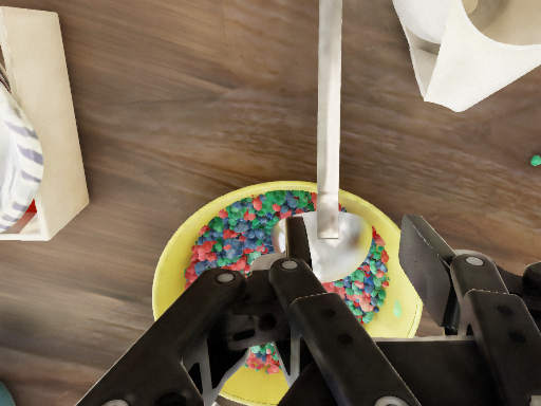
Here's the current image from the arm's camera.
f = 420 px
The silver ladle near x=332, y=238 sits deeper in the scene than the point at x=539, y=353, by 6 inches.
A straight line from the silver ladle near x=332, y=238 to the point at x=423, y=260 would be 4 inches long.
From where the picture was taken, the point at x=389, y=320 is about 12 inches away.
Out of the point at x=80, y=273 and the point at x=423, y=260, closest to the camera is the point at x=423, y=260.
Looking through the camera, the point at x=164, y=243 is about 13 inches away.
Measured from the camera, the point at x=80, y=104 is 11 inches away.
The picture puts the point at x=317, y=357 at a depth of 3 inches.
